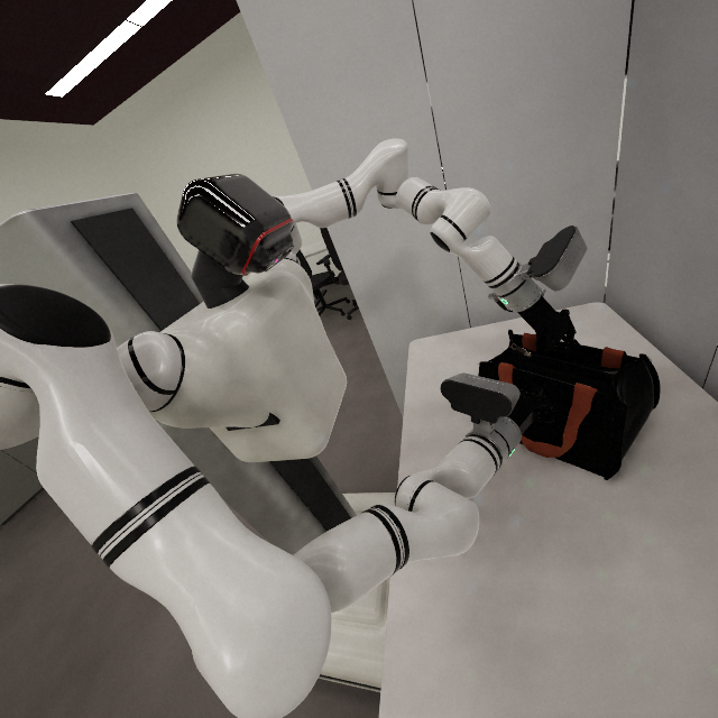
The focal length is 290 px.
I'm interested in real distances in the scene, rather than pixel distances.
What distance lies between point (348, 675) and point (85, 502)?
3.088 ft

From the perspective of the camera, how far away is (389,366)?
1.306 meters

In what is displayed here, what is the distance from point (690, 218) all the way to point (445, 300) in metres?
0.595

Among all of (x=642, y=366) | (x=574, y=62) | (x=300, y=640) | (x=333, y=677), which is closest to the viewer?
(x=300, y=640)

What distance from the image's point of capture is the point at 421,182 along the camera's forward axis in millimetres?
510

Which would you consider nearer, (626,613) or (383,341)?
(626,613)

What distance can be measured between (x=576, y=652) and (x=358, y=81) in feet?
3.906

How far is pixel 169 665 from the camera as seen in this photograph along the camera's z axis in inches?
45.79

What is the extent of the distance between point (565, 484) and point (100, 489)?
0.638m

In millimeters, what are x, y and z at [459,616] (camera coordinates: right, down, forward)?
(147, 376, 420)

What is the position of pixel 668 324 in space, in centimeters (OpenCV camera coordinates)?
(70.4, -7.8, 65.6)

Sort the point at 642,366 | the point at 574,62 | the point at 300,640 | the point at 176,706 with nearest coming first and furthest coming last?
the point at 300,640
the point at 642,366
the point at 574,62
the point at 176,706

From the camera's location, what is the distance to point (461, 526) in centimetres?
28.8

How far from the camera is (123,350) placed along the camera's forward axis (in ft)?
0.926

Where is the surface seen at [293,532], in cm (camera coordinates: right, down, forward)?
(-15.4, 40.6, 67.4)

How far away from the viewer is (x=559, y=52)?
2.068ft

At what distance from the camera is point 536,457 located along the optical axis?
0.566 meters

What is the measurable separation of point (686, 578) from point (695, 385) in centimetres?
38.8

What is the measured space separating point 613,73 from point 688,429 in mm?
758

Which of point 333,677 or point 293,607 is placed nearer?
point 293,607

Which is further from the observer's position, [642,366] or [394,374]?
[394,374]

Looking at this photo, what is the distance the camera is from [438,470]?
1.197 feet

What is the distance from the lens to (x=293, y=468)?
0.647 m
